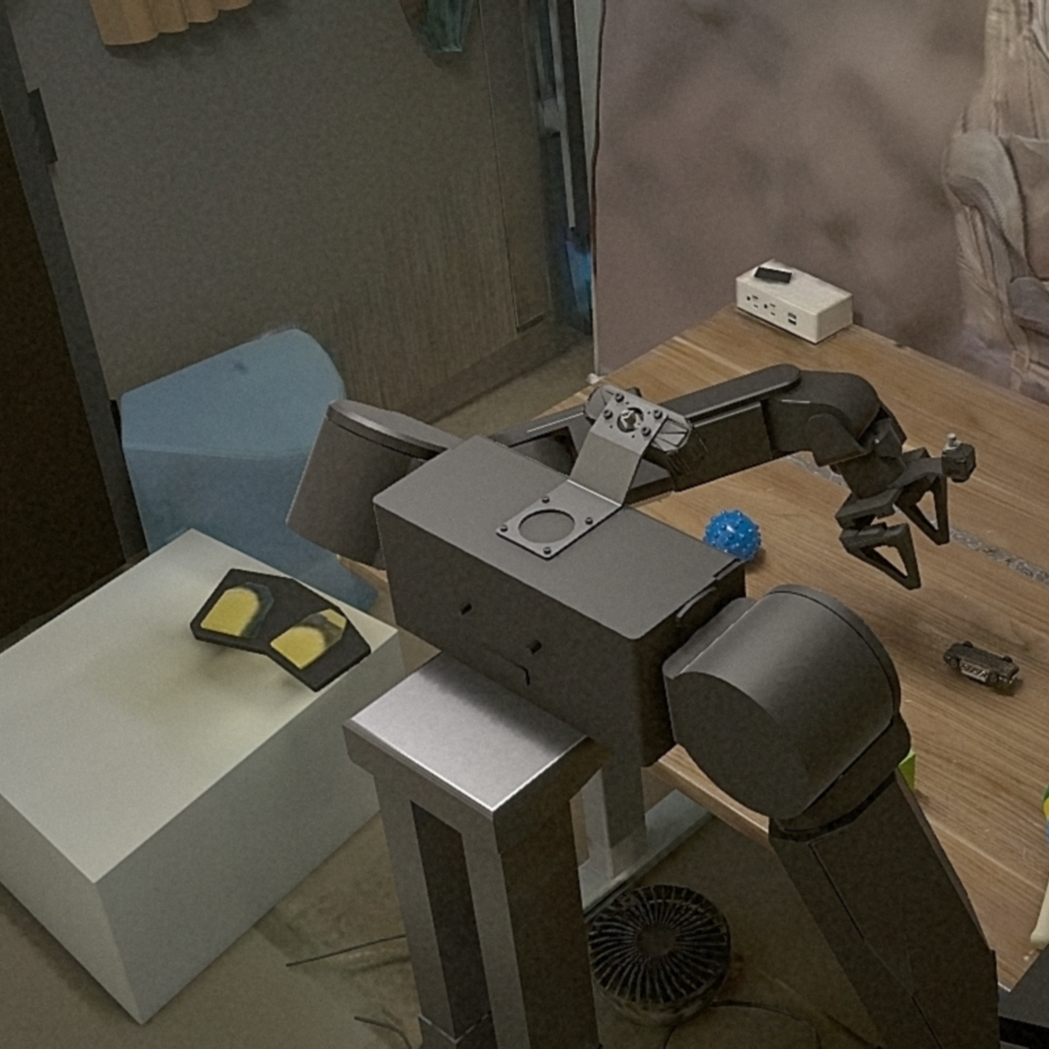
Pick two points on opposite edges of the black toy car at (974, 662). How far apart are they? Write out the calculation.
Actual size ≈ 7.3 cm
Edges: (945, 651), (1014, 678)
Size in the image = √((1014 − 945)² + (678 − 651)²) = 74 px
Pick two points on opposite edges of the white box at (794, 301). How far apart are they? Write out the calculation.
Actual size ≈ 15.4 cm
Edges: (739, 276), (846, 326)
Size in the image = √((846 − 739)² + (326 − 276)²) = 118 px
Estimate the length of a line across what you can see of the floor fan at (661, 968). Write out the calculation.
Actual size ≈ 20.6 cm
Edges: (652, 885), (669, 1027)
Size in the image = √((669 − 652)² + (1027 − 885)²) = 143 px
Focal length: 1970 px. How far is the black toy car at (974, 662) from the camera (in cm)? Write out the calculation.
Depth = focal length × actual size / size in the image = 1970 × 7.3 / 74 = 194.3 cm
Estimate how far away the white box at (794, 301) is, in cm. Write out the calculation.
Depth = focal length × actual size / size in the image = 1970 × 15.4 / 118 = 257.1 cm
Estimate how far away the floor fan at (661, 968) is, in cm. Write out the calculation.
Depth = focal length × actual size / size in the image = 1970 × 20.6 / 143 = 283.8 cm
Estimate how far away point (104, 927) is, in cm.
270.9
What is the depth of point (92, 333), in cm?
345.5
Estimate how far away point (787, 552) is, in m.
2.15
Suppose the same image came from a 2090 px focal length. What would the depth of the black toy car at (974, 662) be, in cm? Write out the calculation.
Depth = focal length × actual size / size in the image = 2090 × 7.3 / 74 = 206.2 cm
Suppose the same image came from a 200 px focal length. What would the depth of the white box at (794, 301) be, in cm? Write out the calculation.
Depth = focal length × actual size / size in the image = 200 × 15.4 / 118 = 26.1 cm
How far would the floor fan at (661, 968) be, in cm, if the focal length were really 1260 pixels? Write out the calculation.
Depth = focal length × actual size / size in the image = 1260 × 20.6 / 143 = 181.5 cm
